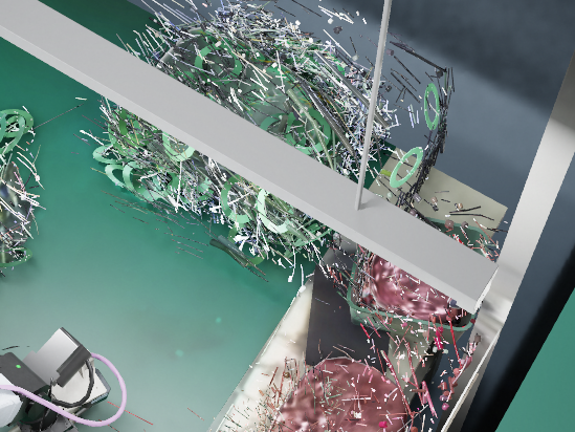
- What's the camera depth reading for the spot at column 61, row 266?
- approx. 2.80 m
- depth from camera for the spot at column 324, row 397
- approx. 2.70 m
- If you measured straight from the spot at column 142, row 317 to the spot at column 169, row 423 with a ruler, what would you get?
- approx. 0.16 m
